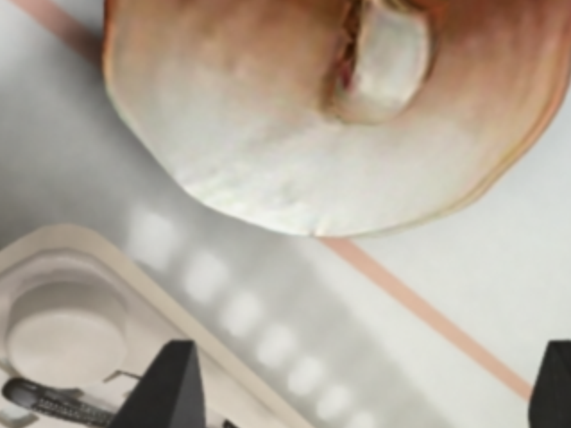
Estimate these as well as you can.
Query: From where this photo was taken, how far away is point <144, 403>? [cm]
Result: It's 7.8 cm away.
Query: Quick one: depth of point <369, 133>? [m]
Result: The camera is 0.133 m from point <369, 133>.
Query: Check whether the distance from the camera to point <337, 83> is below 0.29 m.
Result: yep
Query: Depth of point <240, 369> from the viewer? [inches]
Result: Around 5.9 in.
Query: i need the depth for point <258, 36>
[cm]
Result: About 12.3 cm from the camera.
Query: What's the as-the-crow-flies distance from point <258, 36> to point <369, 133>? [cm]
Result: 2.4 cm
